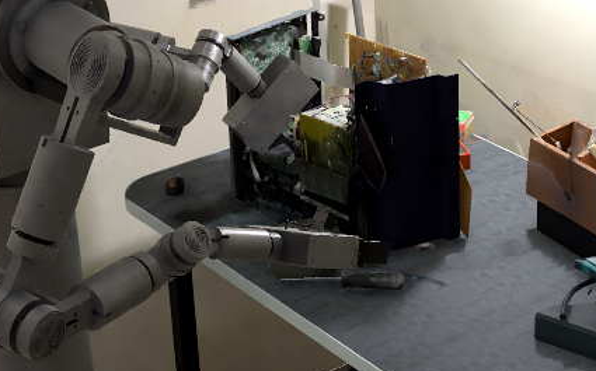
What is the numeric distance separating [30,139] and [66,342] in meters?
0.380

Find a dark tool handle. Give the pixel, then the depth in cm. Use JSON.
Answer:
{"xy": [383, 283], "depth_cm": 252.4}

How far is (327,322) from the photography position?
246.0 centimetres

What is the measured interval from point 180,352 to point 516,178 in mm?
709

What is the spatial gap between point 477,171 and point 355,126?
406 mm

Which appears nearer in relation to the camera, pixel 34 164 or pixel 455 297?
pixel 34 164

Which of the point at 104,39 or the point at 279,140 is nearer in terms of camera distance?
the point at 104,39

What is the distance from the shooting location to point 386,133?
2.538 meters

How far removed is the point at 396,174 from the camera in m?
2.571

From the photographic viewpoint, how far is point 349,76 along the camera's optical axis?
9.057 ft

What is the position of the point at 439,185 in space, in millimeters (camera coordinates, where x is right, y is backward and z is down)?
(229, -2619, 0)

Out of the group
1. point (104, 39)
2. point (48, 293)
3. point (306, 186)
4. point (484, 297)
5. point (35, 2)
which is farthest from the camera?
point (306, 186)

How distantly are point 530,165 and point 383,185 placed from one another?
0.926ft

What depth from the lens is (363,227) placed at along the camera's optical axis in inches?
102.88

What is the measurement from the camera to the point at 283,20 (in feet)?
9.076

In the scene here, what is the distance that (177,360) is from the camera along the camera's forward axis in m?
3.047

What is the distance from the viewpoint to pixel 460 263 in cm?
260.3

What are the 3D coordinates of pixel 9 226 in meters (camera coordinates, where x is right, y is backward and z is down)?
(-0.412, -2.284, 0.058)
